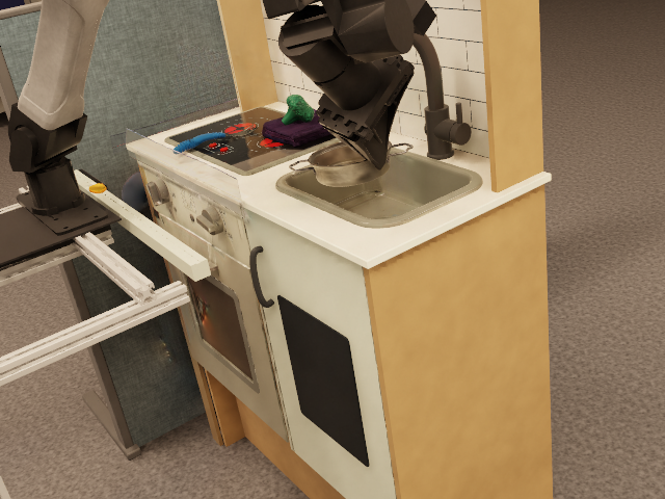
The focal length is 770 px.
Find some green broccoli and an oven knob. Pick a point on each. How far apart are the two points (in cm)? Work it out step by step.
Green broccoli: at (307, 113), depth ≈ 115.6 cm
Oven knob: at (162, 198), depth ≈ 122.9 cm
Gap in the image plane ≈ 26.2 cm
Depth gap = 122.9 - 115.6 = 7.3 cm
Total distance = √(gap in the image plane² + depth gap²) = √(26.2² + 7.3²) = 27.2 cm
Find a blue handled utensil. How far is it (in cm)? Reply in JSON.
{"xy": [186, 146], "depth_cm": 118.6}
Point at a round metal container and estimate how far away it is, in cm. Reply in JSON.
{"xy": [341, 171], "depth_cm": 87.7}
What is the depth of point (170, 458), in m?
1.543
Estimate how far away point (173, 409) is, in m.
1.602
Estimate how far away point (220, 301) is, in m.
1.224
